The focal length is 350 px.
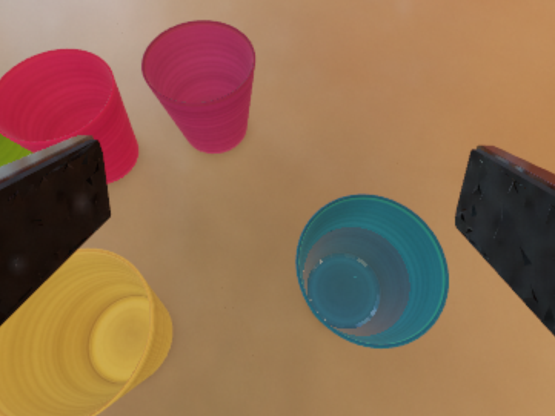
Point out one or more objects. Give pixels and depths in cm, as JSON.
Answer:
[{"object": "blue plastic cup", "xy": [382, 292], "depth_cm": 21.1}, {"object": "purple plastic cup", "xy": [211, 83], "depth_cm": 29.0}]

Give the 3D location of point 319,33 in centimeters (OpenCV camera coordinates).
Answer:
(4.3, -18.3, 34.8)

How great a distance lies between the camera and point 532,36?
1.147 ft

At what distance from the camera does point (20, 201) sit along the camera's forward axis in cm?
6.4

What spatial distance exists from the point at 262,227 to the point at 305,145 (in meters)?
0.082

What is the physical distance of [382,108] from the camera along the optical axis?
31.4 cm

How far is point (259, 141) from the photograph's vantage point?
300 mm

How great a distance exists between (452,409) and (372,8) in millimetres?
364

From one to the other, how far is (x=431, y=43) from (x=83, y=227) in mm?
372

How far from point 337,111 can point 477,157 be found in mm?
240

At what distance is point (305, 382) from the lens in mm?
236

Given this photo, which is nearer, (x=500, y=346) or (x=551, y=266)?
(x=551, y=266)

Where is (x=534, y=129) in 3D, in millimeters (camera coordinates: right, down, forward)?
(228, -72, 307)

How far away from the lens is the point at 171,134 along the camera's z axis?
301 mm

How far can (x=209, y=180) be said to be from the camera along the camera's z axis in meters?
0.286

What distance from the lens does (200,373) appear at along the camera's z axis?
23.7 cm
